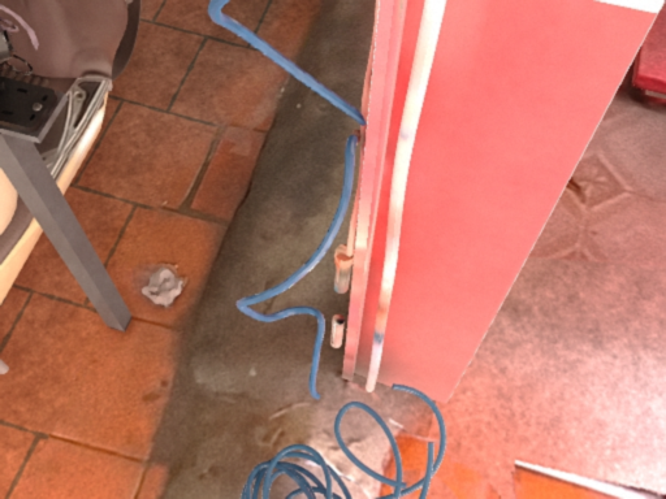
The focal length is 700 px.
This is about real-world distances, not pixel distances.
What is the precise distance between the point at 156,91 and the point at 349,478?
3.866 feet

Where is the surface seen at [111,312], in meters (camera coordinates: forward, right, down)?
(1.519, -0.480, 0.137)

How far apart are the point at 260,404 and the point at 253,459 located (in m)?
0.116

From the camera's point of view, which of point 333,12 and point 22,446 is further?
point 333,12

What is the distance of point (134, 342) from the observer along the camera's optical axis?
1610 millimetres

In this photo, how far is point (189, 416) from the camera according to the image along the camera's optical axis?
151.6cm

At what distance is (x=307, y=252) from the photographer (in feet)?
5.488

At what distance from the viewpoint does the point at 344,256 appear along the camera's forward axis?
1.049 meters

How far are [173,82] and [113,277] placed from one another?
62.1 centimetres

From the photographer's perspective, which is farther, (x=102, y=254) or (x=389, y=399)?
(x=102, y=254)

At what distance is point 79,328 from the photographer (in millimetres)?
1620

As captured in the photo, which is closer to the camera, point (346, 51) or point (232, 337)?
point (232, 337)

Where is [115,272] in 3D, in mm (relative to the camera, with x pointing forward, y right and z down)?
(1694, -526, 55)

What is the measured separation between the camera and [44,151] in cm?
143.1

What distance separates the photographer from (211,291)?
1.667 metres

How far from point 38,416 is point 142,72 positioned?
99.4cm

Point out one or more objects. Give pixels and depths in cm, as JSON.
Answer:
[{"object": "blue hose", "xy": [347, 109], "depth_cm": 79.5}, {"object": "crumpled grey scrap", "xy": [164, 280], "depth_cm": 167.8}]

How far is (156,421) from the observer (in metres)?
1.520
